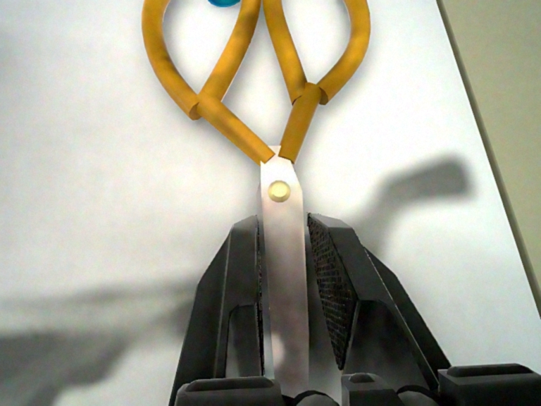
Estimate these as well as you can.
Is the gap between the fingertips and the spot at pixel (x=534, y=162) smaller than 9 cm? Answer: No
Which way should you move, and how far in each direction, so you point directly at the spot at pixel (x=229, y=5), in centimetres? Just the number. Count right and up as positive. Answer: [-2.1, 8.1]
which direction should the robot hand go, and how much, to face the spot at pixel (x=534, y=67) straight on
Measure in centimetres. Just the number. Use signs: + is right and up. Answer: [13.8, 5.2]
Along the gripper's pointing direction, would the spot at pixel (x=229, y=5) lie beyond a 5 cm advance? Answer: Yes
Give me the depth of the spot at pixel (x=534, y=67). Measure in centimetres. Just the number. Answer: 13.9
